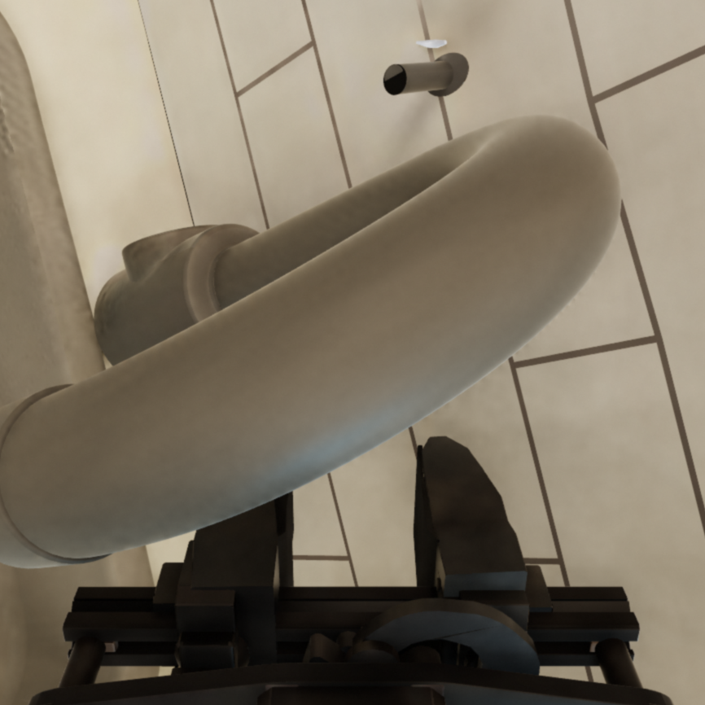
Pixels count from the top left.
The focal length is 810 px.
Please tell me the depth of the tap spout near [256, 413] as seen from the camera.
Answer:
8.8 cm
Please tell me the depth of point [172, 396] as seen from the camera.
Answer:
9.0 cm
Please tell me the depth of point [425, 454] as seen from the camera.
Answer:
17.2 cm
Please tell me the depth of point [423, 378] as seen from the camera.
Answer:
9.0 cm
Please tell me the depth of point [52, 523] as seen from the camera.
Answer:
10.1 cm
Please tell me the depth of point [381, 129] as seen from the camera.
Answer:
21.5 cm
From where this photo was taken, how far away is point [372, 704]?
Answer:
12.0 cm
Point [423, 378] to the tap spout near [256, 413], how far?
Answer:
1.9 cm
